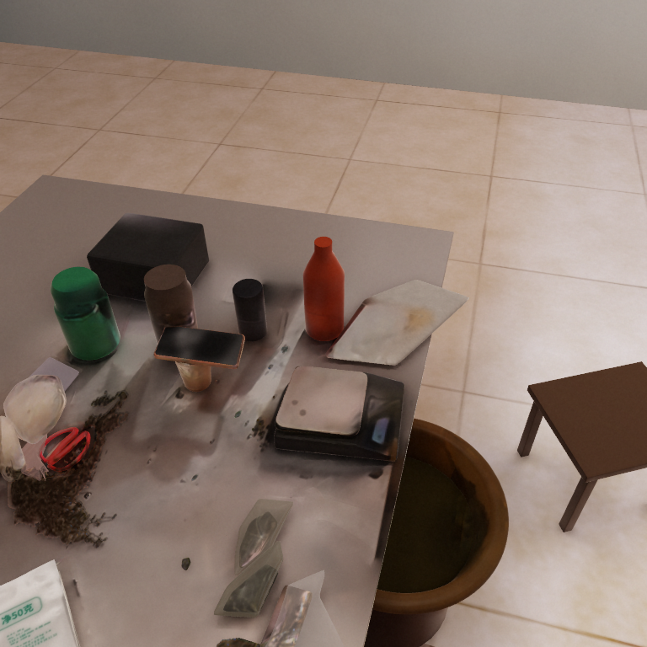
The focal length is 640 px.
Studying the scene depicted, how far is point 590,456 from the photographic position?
4.414ft

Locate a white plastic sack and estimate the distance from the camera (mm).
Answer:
(24, 402), 1136 mm

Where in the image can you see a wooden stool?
(607, 397)

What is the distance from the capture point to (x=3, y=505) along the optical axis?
3.503 feet

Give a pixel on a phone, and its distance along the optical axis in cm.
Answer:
[175, 342], 120.5 cm

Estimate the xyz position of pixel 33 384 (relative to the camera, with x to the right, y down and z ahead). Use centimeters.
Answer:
(-53.1, 11.2, 116.7)

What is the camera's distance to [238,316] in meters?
1.297

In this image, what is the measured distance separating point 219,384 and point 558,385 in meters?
0.789

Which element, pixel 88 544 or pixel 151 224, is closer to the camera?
pixel 88 544

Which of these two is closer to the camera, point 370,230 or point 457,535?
point 457,535

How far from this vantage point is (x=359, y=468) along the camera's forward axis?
1.111 m

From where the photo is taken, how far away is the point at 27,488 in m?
1.072

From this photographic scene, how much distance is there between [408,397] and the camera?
122.6 cm

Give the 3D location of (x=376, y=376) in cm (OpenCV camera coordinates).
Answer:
(10.3, 10.1, 122.4)

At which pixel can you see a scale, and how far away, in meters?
(376, 414), 1.161 meters

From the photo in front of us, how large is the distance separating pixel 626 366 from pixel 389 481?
0.771 meters

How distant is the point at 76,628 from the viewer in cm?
92.2

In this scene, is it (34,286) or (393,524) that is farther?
(34,286)

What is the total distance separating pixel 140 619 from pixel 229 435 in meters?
0.342

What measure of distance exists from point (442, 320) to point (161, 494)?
66.5 cm

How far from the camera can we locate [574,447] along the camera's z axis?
1.361 metres
